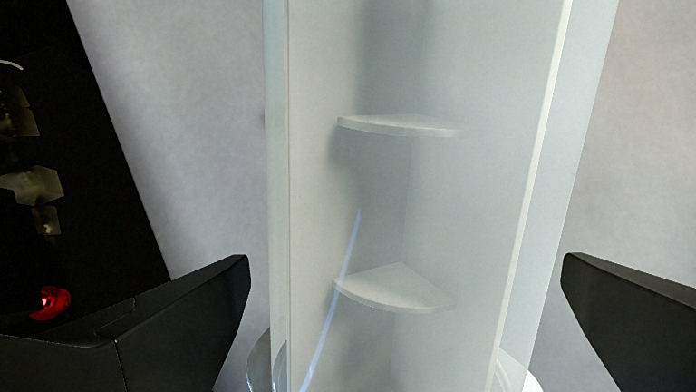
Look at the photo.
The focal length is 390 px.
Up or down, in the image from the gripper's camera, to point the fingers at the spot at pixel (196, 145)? up
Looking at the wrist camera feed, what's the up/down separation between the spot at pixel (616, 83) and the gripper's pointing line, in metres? up 0.048 meters
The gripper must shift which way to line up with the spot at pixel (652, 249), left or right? right
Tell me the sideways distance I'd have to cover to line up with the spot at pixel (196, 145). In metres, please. left 0.106 meters
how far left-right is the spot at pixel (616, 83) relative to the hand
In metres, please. right 0.131 meters
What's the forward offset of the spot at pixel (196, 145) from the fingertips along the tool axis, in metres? roughly 0.113 meters
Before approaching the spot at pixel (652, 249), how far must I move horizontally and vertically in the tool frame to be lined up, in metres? right 0.142 meters / down 0.036 meters
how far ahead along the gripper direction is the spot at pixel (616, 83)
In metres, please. roughly 0.142 meters
